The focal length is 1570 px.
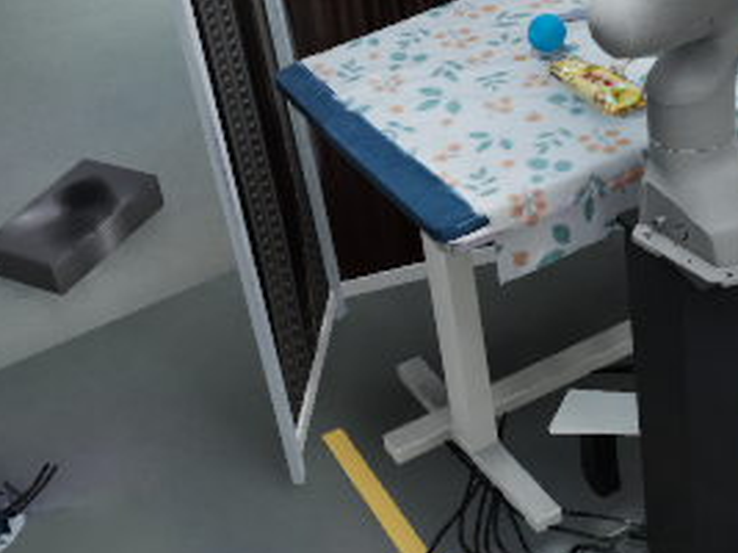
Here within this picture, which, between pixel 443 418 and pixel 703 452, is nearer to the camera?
pixel 703 452

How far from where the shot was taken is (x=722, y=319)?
2130 mm

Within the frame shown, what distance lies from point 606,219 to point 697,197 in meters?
0.310

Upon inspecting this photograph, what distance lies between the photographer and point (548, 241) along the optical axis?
2264mm

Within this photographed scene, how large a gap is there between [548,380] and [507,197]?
79.1 cm

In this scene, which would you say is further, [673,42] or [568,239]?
[568,239]

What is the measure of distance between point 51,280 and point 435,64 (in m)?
1.238

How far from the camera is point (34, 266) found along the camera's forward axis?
134.82 inches

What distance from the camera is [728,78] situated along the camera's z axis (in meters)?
1.939

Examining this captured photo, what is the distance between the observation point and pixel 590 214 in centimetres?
227.5

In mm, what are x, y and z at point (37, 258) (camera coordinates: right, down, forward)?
(-728, -39, 3418)

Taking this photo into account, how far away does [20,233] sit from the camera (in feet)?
11.509

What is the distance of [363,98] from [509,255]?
0.418 metres

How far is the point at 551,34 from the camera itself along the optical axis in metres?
2.484

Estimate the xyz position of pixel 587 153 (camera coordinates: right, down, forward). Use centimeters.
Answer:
(31.5, -17.8, 227.7)

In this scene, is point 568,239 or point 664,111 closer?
point 664,111

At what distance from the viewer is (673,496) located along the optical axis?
7.749 feet
